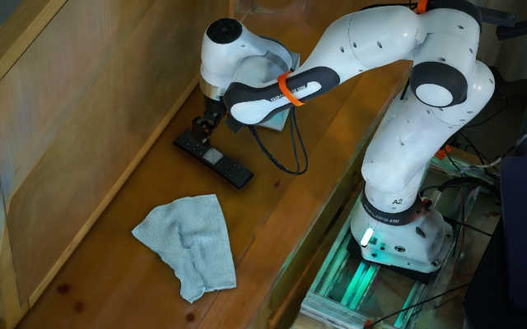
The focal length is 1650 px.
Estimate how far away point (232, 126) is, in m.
3.296
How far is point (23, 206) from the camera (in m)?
3.075
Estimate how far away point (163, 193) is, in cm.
353.6
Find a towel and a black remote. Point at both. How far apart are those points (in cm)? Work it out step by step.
Towel: pixel (191, 251), depth ≈ 344.4 cm
Black remote: pixel (217, 164), depth ≈ 355.0 cm
Difference in the image plane ≈ 18.8 cm
Depth difference = 355.0 − 344.4 = 10.6 cm
Distance = √(difference in the image plane² + depth difference²) = √(18.8² + 10.6²) = 21.6 cm
